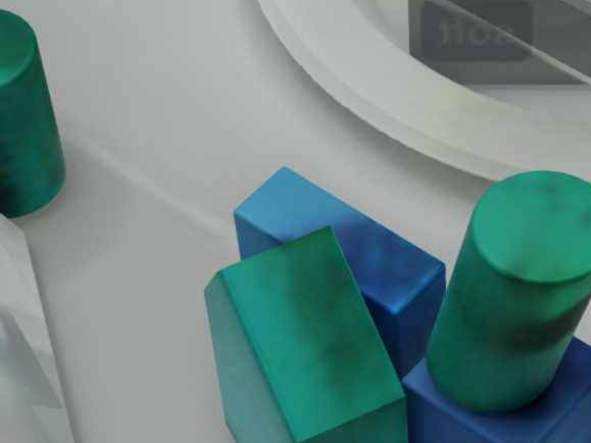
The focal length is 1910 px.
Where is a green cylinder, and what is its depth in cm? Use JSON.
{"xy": [512, 280], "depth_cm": 34.0}
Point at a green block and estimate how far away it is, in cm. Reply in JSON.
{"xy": [269, 332], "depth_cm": 38.5}
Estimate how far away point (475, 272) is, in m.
0.348
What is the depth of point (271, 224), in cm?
42.7
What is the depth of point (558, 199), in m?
0.350
